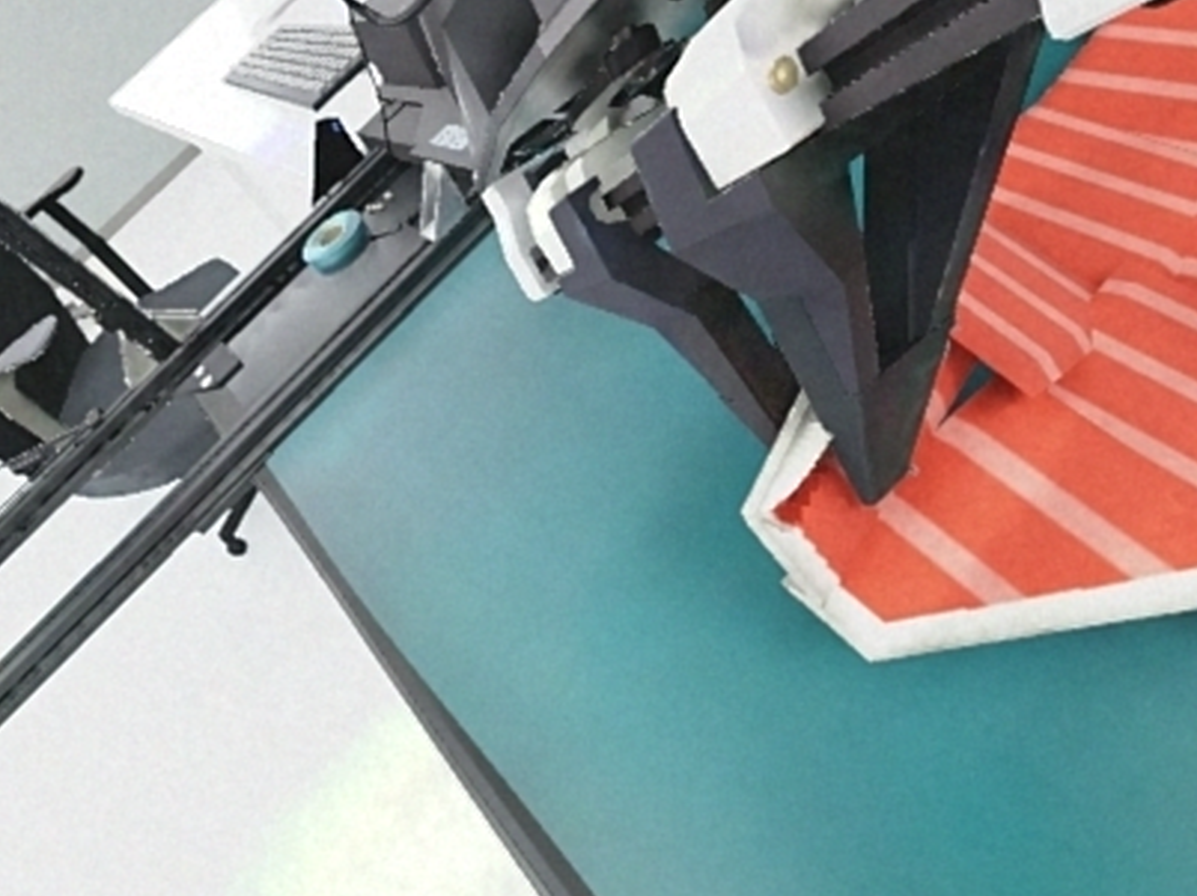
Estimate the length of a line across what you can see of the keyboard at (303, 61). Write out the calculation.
Physical size ~ 13.3 cm
Edges: (268, 97), (341, 24)
Size in the image = sqrt((341 - 268)**2 + (97 - 24)**2) = 103 px
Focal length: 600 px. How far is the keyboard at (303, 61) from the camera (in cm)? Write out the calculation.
Distance = focal length * physical size / size in the image = 600 * 13.3 / 103 = 77.5 cm
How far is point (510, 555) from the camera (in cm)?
24.8
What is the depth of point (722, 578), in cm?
20.5
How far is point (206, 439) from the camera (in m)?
1.025
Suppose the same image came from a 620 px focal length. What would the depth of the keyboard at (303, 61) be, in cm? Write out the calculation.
Distance = focal length * physical size / size in the image = 620 * 13.3 / 103 = 80.1 cm
